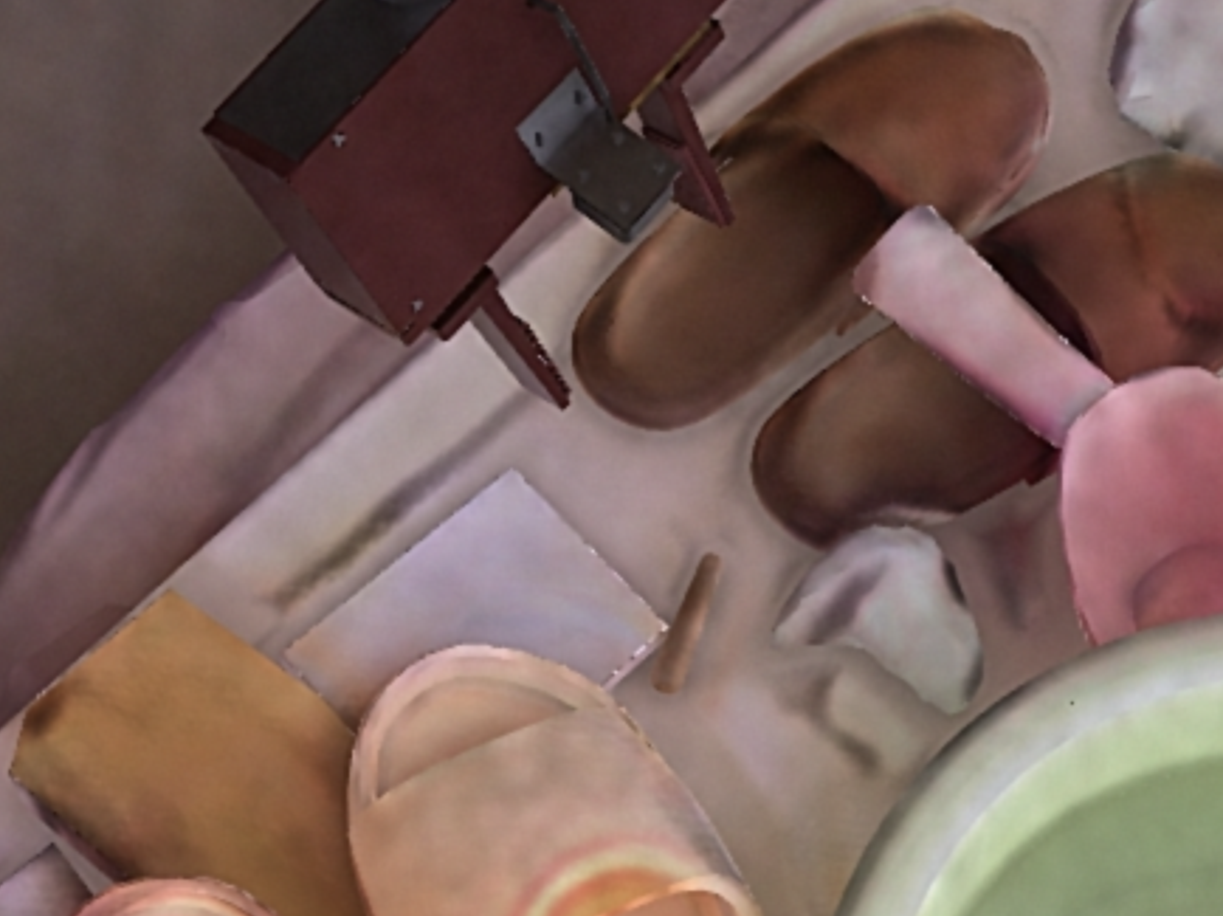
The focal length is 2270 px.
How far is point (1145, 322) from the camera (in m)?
0.914
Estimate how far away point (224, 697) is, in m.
0.870
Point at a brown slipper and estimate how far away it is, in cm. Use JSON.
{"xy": [866, 111], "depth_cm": 95.7}
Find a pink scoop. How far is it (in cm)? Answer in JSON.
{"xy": [1162, 503], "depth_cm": 90.5}
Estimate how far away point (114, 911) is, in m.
0.758
